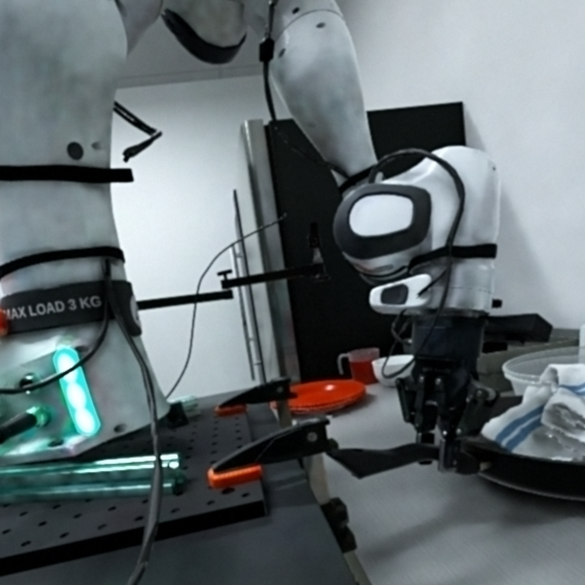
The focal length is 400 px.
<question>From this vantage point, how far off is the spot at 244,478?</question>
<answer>0.282 m from the camera.</answer>
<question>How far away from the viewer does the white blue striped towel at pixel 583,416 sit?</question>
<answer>0.455 m or so.</answer>
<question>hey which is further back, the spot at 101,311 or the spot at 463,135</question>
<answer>That would be the spot at 463,135.</answer>
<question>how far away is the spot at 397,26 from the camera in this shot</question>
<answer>It's about 1.877 m away.</answer>
